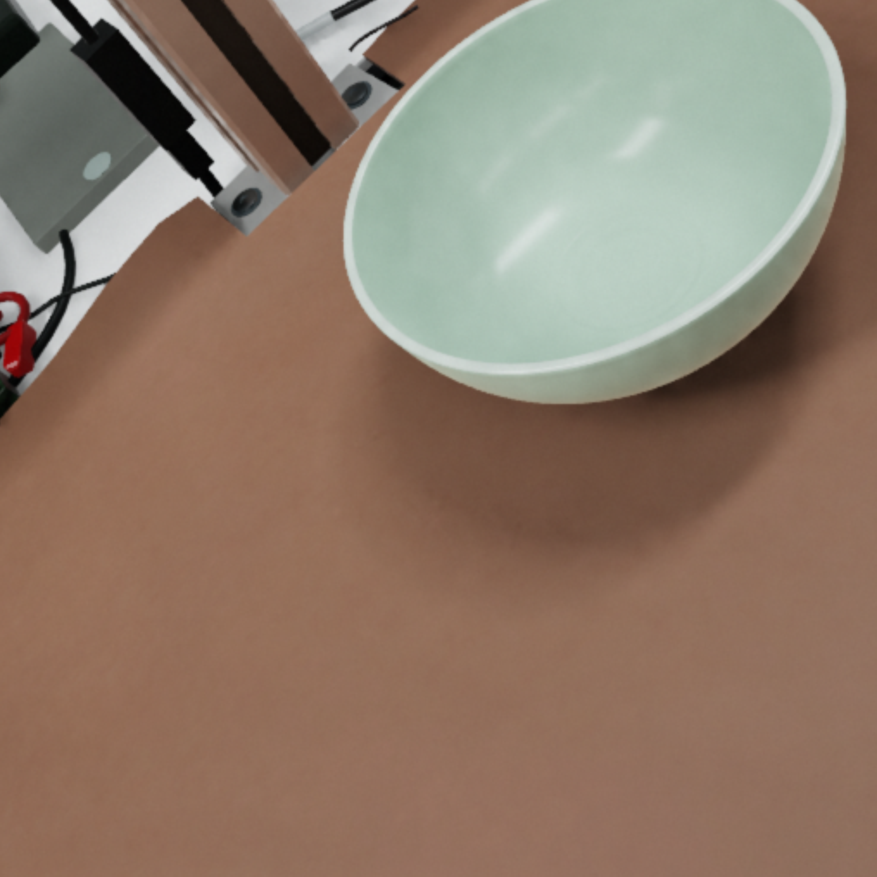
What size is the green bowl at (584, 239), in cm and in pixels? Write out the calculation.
Physical size: about 13.3 cm
Edges: (364, 309), (842, 70)
Size in the image = sqrt((842 - 364)^2 + (309 - 70)^2) = 534 px
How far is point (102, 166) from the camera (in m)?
0.524
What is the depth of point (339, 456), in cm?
36.6
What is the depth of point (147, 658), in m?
0.363
